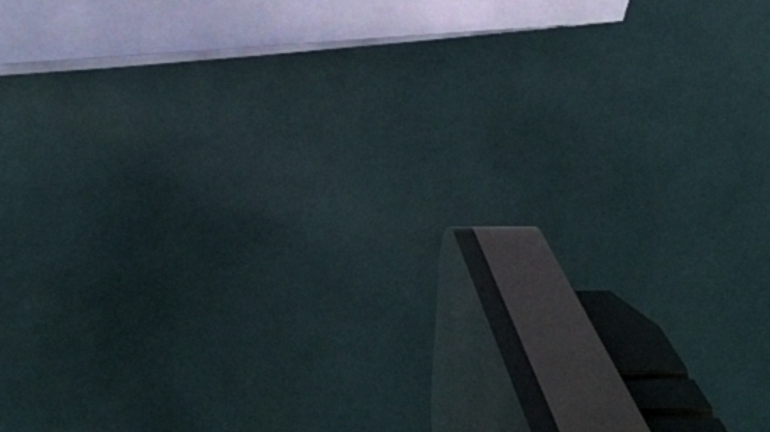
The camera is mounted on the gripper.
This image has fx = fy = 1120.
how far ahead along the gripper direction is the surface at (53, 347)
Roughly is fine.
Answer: I'd say 2 in.
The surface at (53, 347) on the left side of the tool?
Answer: Yes.
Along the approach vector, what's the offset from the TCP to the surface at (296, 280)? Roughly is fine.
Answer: Roughly 2 in ahead of the tips.
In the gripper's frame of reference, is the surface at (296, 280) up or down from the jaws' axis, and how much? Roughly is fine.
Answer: Move the gripper 1 in down.
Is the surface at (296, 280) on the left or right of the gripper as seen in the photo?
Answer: Right, I think.
